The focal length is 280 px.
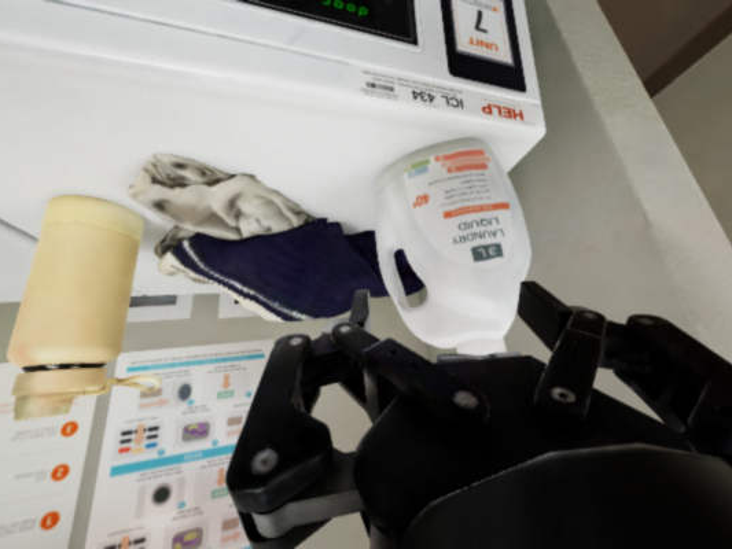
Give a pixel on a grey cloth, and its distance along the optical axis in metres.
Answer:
(210, 190), 0.357 metres

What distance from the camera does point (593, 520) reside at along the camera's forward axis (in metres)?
0.030

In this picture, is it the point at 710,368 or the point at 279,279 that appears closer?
the point at 710,368

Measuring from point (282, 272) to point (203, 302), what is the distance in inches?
24.41

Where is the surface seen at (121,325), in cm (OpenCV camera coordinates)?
(-30.8, 6.6, 39.4)

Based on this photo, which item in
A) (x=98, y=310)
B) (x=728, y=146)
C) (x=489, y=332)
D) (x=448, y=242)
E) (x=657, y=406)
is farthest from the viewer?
(x=728, y=146)

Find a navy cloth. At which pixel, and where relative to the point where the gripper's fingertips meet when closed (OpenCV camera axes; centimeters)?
(301, 265), offset (-14.4, -2.4, 28.7)

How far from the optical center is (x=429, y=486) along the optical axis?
59 millimetres

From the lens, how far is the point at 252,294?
45.9cm

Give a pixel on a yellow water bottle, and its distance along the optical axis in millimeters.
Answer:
(80,313), 357 millimeters

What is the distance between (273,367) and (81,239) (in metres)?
0.425

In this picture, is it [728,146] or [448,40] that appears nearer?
[448,40]

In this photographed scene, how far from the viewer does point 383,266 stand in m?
0.366

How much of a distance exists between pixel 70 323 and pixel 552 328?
471 millimetres

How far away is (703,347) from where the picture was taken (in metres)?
0.082

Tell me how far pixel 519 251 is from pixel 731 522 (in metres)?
0.293

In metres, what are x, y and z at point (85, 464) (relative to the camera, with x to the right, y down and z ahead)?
(-0.675, 0.466, 0.762)

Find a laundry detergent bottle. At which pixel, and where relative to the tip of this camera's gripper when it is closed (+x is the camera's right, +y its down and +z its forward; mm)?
(478, 202), offset (82, -91, 135)

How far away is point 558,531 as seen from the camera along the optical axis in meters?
0.031

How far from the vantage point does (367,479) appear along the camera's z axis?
0.210ft

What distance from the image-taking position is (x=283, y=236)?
1.463 feet
